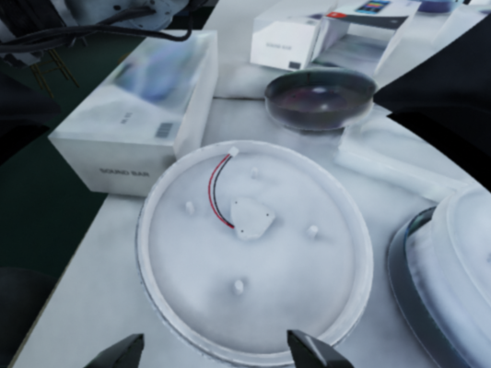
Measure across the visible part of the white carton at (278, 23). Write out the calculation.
True size ≈ 14.5 cm
Endpoints: (254, 19), (318, 32)
Apparent size = √((318 − 254)² + (32 − 19)²) = 65 px
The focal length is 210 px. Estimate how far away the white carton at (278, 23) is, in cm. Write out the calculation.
Distance = focal length × true size / apparent size = 210 × 14.5 / 65 = 46.8 cm
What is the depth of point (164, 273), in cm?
15.0
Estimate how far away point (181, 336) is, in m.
0.118
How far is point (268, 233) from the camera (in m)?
0.167
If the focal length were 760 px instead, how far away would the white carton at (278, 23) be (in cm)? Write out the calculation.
Distance = focal length × true size / apparent size = 760 × 14.5 / 65 = 169.5 cm
